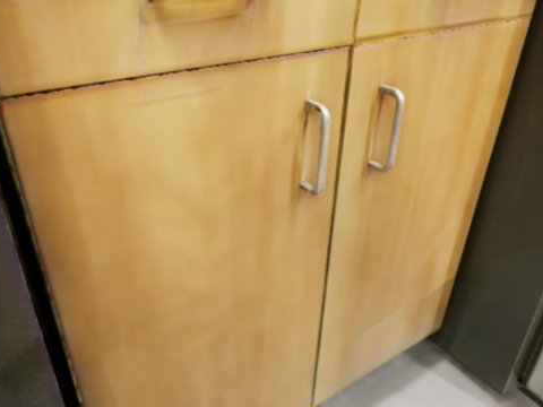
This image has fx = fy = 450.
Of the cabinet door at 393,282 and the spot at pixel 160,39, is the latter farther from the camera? no
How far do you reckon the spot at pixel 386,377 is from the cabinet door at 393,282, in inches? From the spot at pixel 386,377 to the cabinet door at 393,282 it is 12.1 inches.
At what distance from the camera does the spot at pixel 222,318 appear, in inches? From the viewpoint of this photo, the spot at pixel 222,318 is 21.5 inches away.
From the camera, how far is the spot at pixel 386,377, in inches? The distance from the camera to the spot at pixel 386,377 comes out to 37.6 inches.
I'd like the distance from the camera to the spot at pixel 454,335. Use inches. From the look of it, the spot at pixel 454,335 is 37.8 inches from the camera.
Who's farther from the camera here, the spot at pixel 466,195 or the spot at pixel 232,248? Of the spot at pixel 466,195 and the spot at pixel 232,248, the more remote from the camera is the spot at pixel 466,195.
